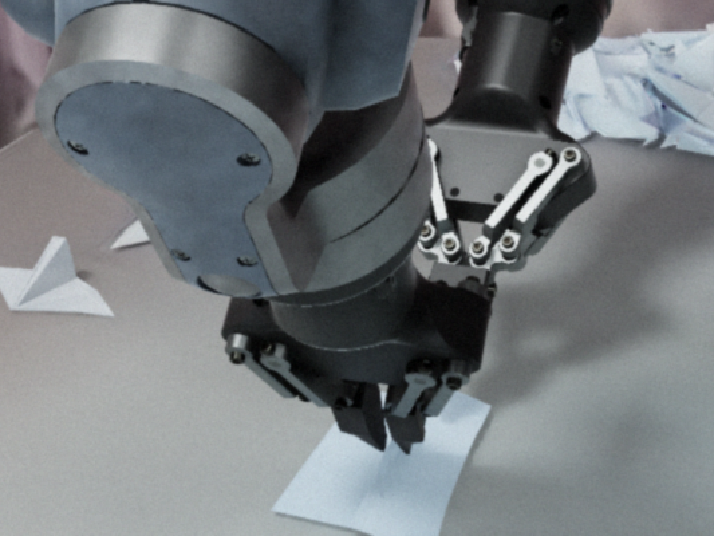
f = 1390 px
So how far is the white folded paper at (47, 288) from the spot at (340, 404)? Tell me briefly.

Looks like 273 mm.

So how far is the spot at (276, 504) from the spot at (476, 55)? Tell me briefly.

Looks like 219 mm.

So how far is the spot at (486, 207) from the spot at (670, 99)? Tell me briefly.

Looks like 366 mm.

